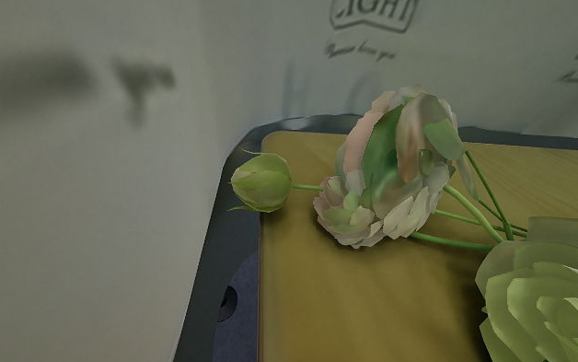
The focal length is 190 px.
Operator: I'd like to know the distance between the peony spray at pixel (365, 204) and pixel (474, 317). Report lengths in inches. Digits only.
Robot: 2.7
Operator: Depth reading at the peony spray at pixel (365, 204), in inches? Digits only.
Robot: 3.0
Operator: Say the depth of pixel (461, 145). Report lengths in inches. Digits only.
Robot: 3.1
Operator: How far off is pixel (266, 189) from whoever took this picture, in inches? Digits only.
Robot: 3.0
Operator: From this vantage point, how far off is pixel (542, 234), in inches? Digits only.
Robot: 2.8
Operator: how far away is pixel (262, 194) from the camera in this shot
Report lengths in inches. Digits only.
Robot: 3.0
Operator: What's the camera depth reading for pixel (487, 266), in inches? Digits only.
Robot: 3.1
